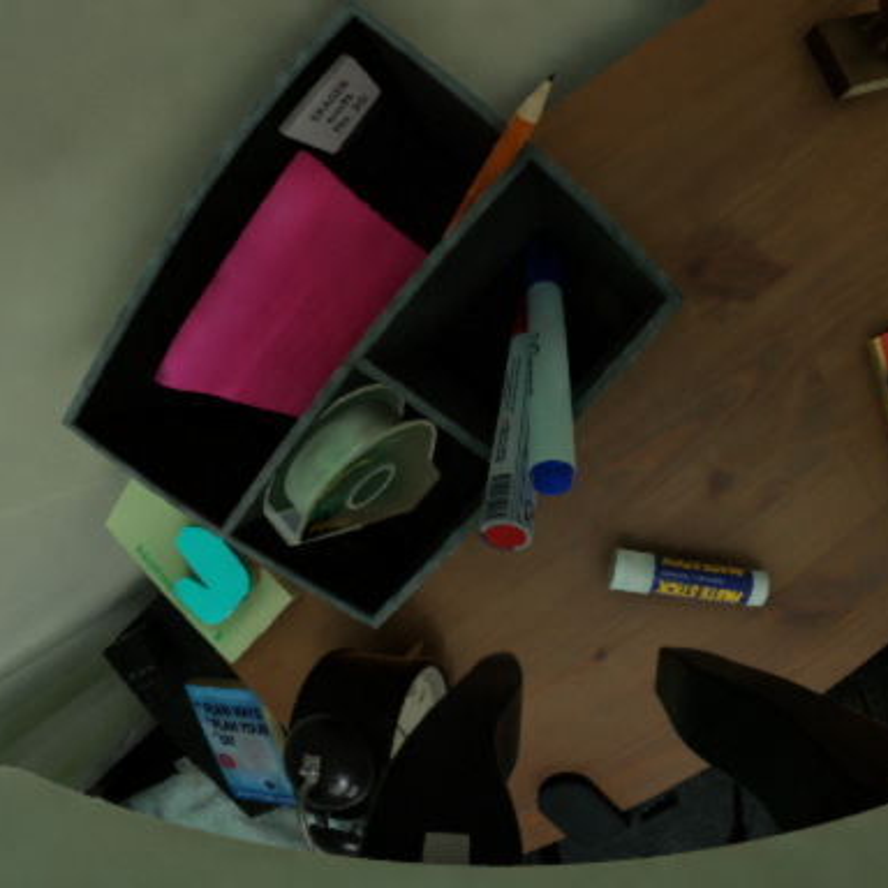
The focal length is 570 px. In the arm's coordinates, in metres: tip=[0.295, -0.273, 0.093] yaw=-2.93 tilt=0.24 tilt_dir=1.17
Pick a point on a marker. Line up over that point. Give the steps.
Marker: at (505, 523)
Spot straight below the gripper: (580, 521)
Error right in the picture ≈ -0.028 m
Error up in the picture ≈ 0.034 m
Picture right, in the arm's axes = (cos(yaw), sin(yaw)) = (cos(-2.93), sin(-2.93)) = (-0.978, -0.210)
Picture up, in the arm's axes = (-sin(yaw), cos(yaw)) = (0.210, -0.978)
Move = error right × picture right + error up × picture up = -0.028 × (-0.978, -0.210) + 0.034 × (0.210, -0.978) = (0.035, -0.027) m
New position = tip + move = (0.295, -0.273) + (0.035, -0.027) = (0.330, -0.300) m
Length of the move = √(0.035² + (-0.027)²) = 0.044 m
Lined up already (within 0.02 m)? 0.044 ≥ 0.02, so no
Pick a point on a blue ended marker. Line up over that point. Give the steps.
Blue ended marker: at (553, 417)
Spot straight below the gripper: (580, 521)
Error right in the picture ≈ -0.015 m
Error up in the picture ≈ 0.064 m
Picture right, in the arm's axes = (cos(yaw), sin(yaw)) = (cos(-2.93), sin(-2.93)) = (-0.978, -0.210)
Picture up, in the arm's axes = (-sin(yaw), cos(yaw)) = (0.210, -0.978)
Move = error right × picture right + error up × picture up = -0.015 × (-0.978, -0.210) + 0.064 × (0.210, -0.978) = (0.028, -0.059) m
New position = tip + move = (0.295, -0.273) + (0.028, -0.059) = (0.323, -0.332) m
Length of the move = √(0.028² + (-0.059)²) = 0.065 m
Lined up already (within 0.02 m)? 0.065 ≥ 0.02, so no
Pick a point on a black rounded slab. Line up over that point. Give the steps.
Black rounded slab: at (590, 824)
Spot straight below the gripper: (580, 521)
Error right in the picture ≈ 0.029 m
Error up in the picture ≈ -0.205 m
Picture right, in the arm's axes = (cos(yaw), sin(yaw)) = (cos(-2.93), sin(-2.93)) = (-0.978, -0.210)
Picture up, in the arm's axes = (-sin(yaw), cos(yaw)) = (0.210, -0.978)
Move = error right × picture right + error up × picture up = 0.029 × (-0.978, -0.210) + (-0.205) × (0.210, -0.978) = (-0.071, 0.194) m
New position = tip + move = (0.295, -0.273) + (-0.071, 0.194) = (0.224, -0.079) m
Length of the move = √((-0.071)² + 0.194²) = 0.207 m
Lined up already (within 0.02 m)? 0.207 ≥ 0.02, so no
